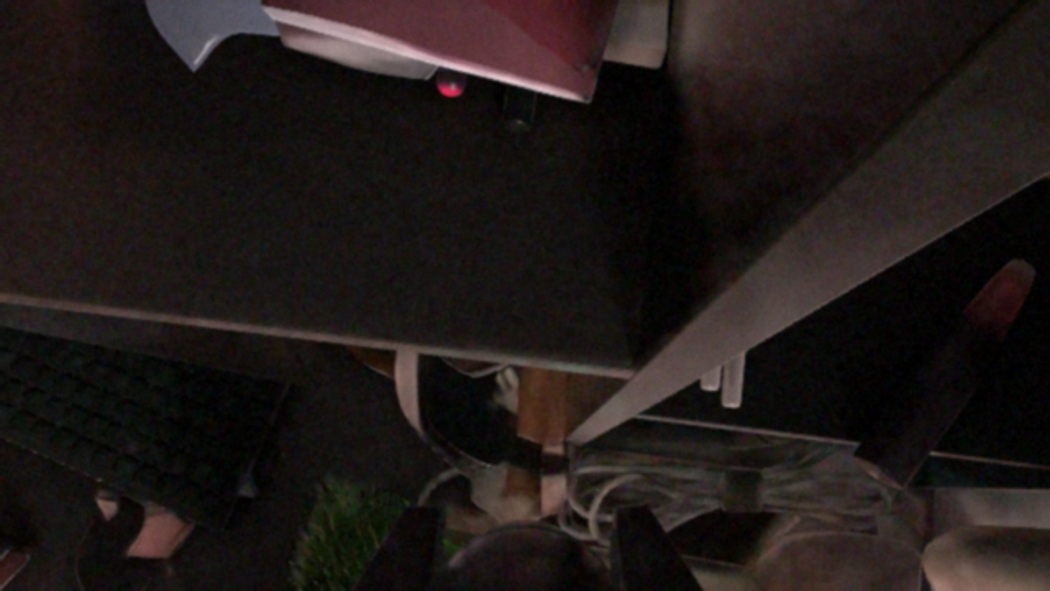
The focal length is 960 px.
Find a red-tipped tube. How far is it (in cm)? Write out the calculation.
Position in the image: (904, 442)
Edges: (874, 477), (983, 325)
Size in pixels = sqrt((983 - 874)^2 + (477 - 325)^2) = 187 px
True size: about 7.6 cm
Distance from the camera = focal length * true size / size in pixels = 960 * 7.6 / 187 = 39.0 cm
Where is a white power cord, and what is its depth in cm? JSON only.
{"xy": [744, 491], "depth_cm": 66.5}
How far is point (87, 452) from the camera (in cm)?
70.7
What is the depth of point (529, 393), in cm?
69.5
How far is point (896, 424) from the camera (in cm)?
38.0
